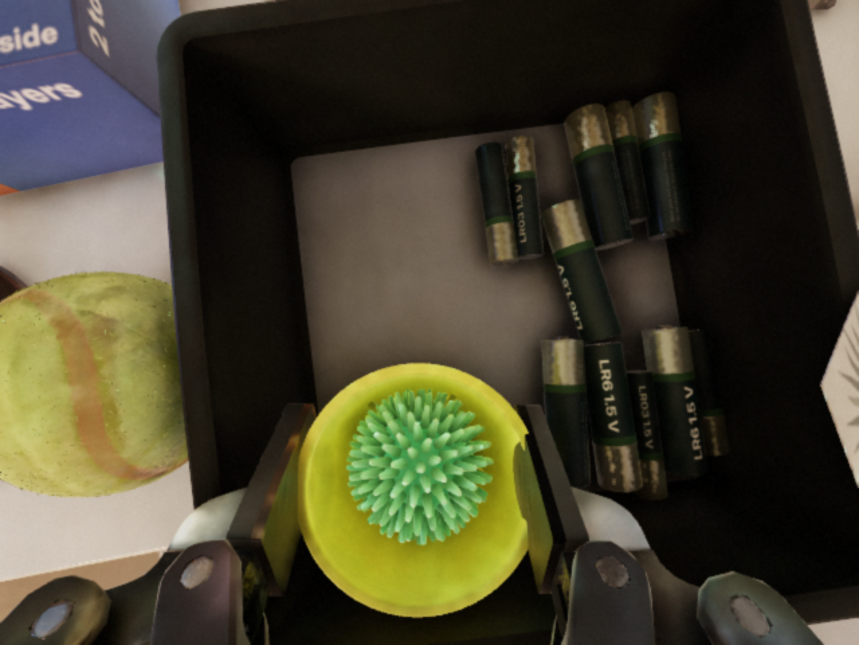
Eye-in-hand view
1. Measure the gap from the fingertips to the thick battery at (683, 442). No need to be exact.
I'd put it at 9 centimeters.
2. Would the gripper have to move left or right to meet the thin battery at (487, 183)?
Hmm, right.
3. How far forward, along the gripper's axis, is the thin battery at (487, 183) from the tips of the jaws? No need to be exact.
6 centimeters more.
